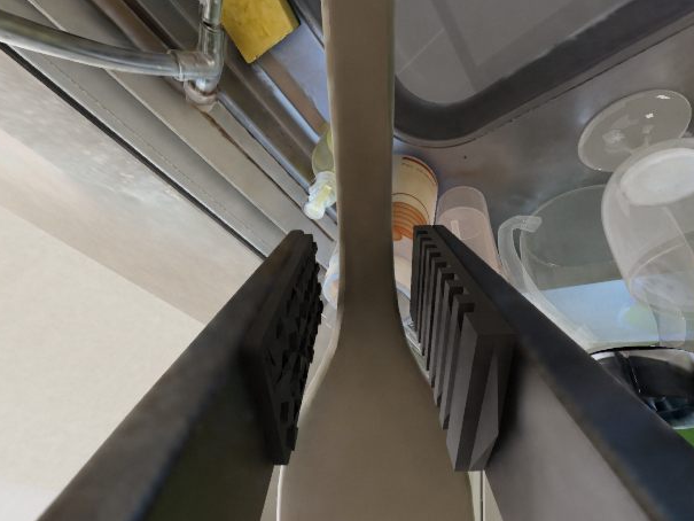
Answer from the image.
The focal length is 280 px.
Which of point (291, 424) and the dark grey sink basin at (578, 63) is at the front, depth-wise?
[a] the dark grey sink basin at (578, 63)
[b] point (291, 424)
b
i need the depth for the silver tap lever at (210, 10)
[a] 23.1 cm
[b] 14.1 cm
a
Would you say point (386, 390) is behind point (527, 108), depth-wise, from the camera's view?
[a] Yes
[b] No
b
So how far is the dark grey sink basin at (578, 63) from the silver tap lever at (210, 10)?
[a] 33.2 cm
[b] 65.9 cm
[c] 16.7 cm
a
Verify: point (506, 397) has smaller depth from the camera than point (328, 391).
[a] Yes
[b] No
a
